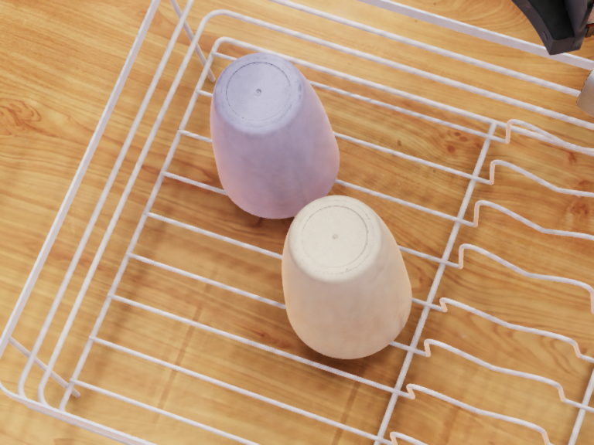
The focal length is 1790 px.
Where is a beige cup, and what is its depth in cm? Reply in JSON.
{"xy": [348, 317], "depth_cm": 103.3}
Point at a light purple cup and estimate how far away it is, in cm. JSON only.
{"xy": [276, 119], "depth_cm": 103.7}
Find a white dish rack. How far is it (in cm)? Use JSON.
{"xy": [116, 93], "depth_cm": 107.0}
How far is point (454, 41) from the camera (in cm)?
119.6
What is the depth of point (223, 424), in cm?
111.1
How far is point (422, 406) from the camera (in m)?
1.106
